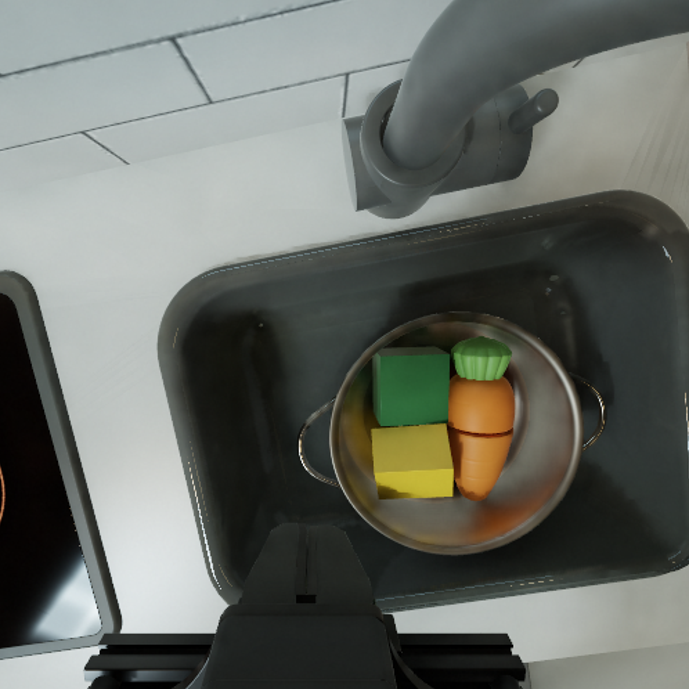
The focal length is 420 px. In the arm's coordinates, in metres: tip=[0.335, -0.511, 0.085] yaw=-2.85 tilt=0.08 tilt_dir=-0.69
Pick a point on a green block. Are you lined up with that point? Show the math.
Green block: pixel (426, 383)
Where the gripper would land: (320, 439)
Error right in the image ≈ 0.057 m
Error up in the image ≈ 0.041 m
Image right, in the arm's axes = (cos(yaw), sin(yaw)) = (cos(-2.85), sin(-2.85)) = (-0.958, -0.287)
Image up, in the arm's axes = (-sin(yaw), cos(yaw)) = (0.287, -0.958)
Move = error right * image right + error up * image up = 0.057 * (-0.958, -0.287) + 0.041 * (0.287, -0.958) = (-0.043, -0.056) m
New position = tip + move = (0.335, -0.511) + (-0.043, -0.056) = (0.292, -0.567) m
Distance to move = sqrt((-0.043)^2 + (-0.056)^2) = 0.071 m
Lined up (within 0.02 m)? 0.071 >= 0.02, so no
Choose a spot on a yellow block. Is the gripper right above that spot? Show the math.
Yellow block: pixel (397, 457)
Where the gripper would land: (320, 439)
Error right in the image ≈ 0.042 m
Error up in the image ≈ 0.004 m
Image right, in the arm's axes = (cos(yaw), sin(yaw)) = (cos(-2.85), sin(-2.85)) = (-0.958, -0.287)
Image up, in the arm's axes = (-sin(yaw), cos(yaw)) = (0.287, -0.958)
Move = error right * image right + error up * image up = 0.042 * (-0.958, -0.287) + 0.004 * (0.287, -0.958) = (-0.039, -0.016) m
New position = tip + move = (0.335, -0.511) + (-0.039, -0.016) = (0.296, -0.527) m
Distance to move = sqrt((-0.039)^2 + (-0.016)^2) = 0.042 m
Lined up (within 0.02 m)? 0.042 >= 0.02, so no
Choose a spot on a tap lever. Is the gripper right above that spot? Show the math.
Tap lever: pixel (520, 122)
Where the gripper would land: (320, 439)
Error right in the image ≈ 0.067 m
Error up in the image ≈ 0.141 m
Image right, in the arm's axes = (cos(yaw), sin(yaw)) = (cos(-2.85), sin(-2.85)) = (-0.958, -0.287)
Image up, in the arm's axes = (-sin(yaw), cos(yaw)) = (0.287, -0.958)
Move = error right * image right + error up * image up = 0.067 * (-0.958, -0.287) + 0.141 * (0.287, -0.958) = (-0.024, -0.154) m
New position = tip + move = (0.335, -0.511) + (-0.024, -0.154) = (0.311, -0.665) m
Distance to move = sqrt((-0.024)^2 + (-0.154)^2) = 0.156 m
Lined up (within 0.02 m)? 0.156 >= 0.02, so no
